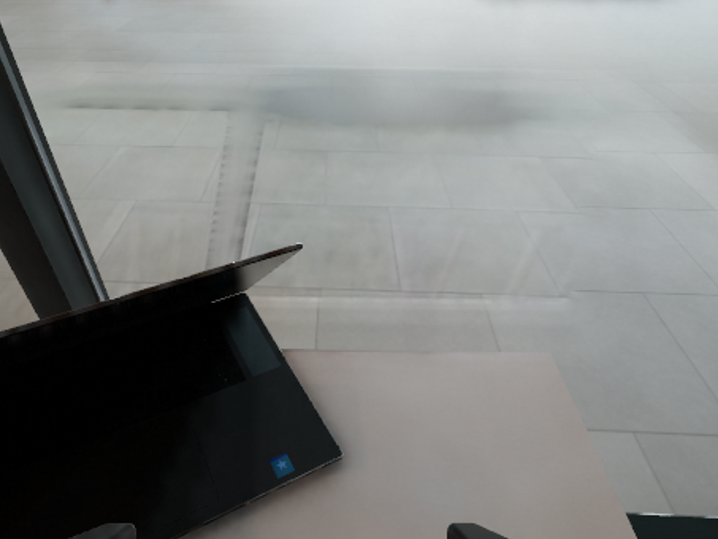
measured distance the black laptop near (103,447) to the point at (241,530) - 146 mm
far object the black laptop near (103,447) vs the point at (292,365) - the point at (292,365)
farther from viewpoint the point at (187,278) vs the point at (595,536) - the point at (595,536)
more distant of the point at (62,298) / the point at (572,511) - the point at (62,298)
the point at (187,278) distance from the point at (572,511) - 370 mm
